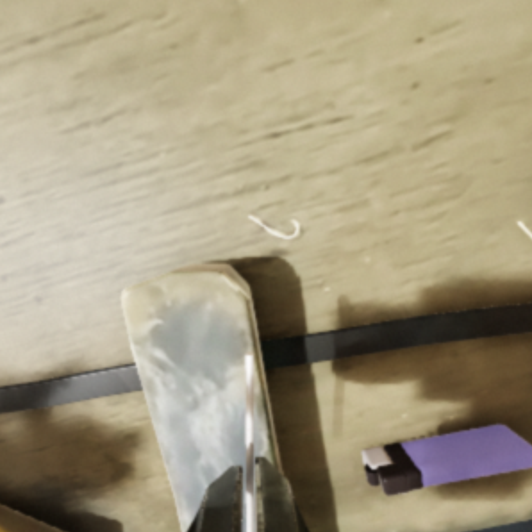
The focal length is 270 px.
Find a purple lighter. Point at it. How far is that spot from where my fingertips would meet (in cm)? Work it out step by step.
Where the fingertips would meet: at (250, 468), depth ≈ 8.6 cm
Purple lighter: at (402, 461), depth ≈ 14.0 cm
Ahead = object depth - fingertip depth = 14.0 - 8.6 = 5.4 cm
Right of the fingertips ≈ 8.0 cm
Down from the fingertips ≈ 3.4 cm
Distance = √(ahead² + right² + down²) = √(5.4² + 8.0² + 3.4²) = 10.2 cm
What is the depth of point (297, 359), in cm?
14.3
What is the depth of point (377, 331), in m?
0.140
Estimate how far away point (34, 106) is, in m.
0.128
